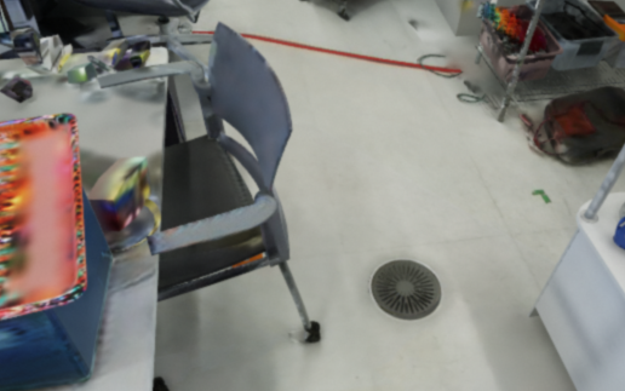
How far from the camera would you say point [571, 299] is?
about 1.41 m

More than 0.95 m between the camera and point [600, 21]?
yes

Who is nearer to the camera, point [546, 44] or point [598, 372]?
point [598, 372]

